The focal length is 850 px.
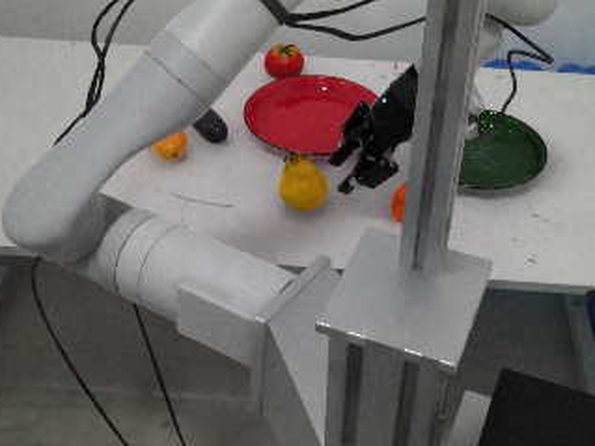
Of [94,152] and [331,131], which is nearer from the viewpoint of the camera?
[94,152]

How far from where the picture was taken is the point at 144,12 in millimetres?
1928

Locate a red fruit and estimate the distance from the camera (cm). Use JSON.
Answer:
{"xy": [282, 55], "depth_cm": 158.0}

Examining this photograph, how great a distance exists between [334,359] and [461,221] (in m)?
0.75

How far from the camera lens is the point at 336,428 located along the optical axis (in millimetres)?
646

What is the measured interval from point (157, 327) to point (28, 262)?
391 mm

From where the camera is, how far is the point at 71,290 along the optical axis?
79.04 inches

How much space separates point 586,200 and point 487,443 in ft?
2.31

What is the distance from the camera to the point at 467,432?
2.756 ft

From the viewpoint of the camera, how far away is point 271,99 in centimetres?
155.1

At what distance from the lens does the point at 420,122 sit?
53.8 centimetres

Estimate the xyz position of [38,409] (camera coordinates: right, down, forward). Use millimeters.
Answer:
(-521, 376, 1752)

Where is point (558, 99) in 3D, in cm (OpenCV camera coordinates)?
(48.9, -23.1, 157.5)

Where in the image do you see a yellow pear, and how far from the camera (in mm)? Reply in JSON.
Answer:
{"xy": [301, 185], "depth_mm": 1288}

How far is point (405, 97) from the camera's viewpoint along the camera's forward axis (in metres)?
1.17

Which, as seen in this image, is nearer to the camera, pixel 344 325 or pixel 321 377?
pixel 344 325

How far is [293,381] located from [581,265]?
66.8 cm

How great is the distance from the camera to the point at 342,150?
1293mm

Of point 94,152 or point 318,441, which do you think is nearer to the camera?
point 318,441
